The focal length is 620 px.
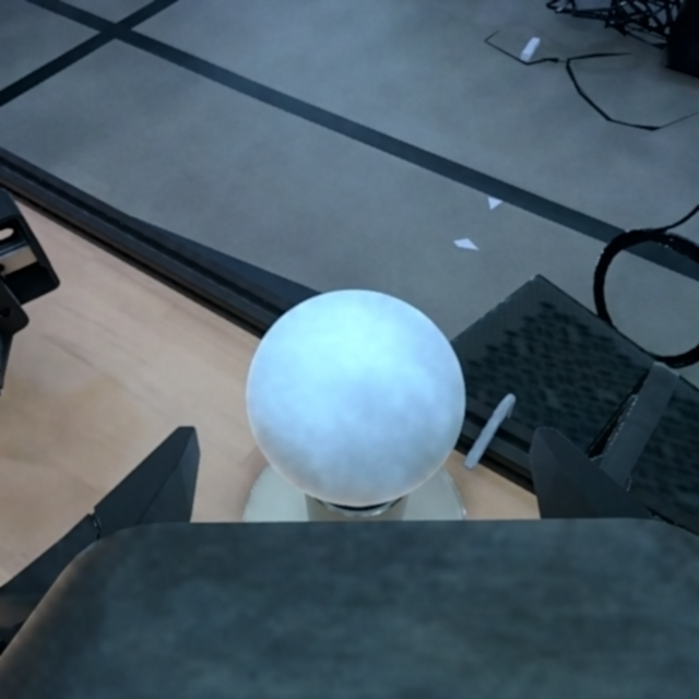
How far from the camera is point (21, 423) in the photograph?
31.0 cm

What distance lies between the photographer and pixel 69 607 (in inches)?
1.20

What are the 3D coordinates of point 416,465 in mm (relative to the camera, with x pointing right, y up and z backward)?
(16, -28, -151)

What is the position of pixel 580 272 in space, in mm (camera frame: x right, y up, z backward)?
(556, 185, -1488)

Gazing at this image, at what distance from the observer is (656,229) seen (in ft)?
3.63

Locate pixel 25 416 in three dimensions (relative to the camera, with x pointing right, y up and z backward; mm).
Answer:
(-164, -34, -312)

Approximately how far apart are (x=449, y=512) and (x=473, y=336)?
433 millimetres

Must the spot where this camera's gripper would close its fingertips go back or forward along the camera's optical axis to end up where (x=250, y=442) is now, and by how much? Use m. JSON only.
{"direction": "forward", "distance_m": 0.154}

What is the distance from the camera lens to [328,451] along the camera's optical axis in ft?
0.47

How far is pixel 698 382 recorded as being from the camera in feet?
4.30

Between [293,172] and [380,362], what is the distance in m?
1.63

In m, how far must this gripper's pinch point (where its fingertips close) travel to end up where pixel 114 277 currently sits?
0.27

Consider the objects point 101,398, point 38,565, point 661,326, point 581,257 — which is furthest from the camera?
point 581,257

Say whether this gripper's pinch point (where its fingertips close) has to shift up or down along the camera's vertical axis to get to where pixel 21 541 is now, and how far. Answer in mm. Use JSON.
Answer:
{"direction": "down", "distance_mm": 62}

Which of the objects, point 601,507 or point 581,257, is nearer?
point 601,507

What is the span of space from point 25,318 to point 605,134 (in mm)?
1853

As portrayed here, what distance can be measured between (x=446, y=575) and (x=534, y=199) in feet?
5.65

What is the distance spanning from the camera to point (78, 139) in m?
1.76

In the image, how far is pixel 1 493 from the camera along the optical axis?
28.9 centimetres

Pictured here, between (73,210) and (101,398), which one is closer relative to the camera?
(101,398)

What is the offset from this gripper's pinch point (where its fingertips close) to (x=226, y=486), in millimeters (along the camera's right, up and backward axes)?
(-62, -41, -141)

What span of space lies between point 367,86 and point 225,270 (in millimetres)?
1760

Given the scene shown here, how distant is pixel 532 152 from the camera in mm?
1744

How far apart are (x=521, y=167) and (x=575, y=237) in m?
0.28

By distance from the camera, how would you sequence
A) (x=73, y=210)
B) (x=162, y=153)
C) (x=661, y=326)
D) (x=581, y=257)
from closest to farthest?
(x=73, y=210) → (x=661, y=326) → (x=581, y=257) → (x=162, y=153)

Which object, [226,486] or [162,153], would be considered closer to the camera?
[226,486]

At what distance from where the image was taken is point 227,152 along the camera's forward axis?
5.688ft
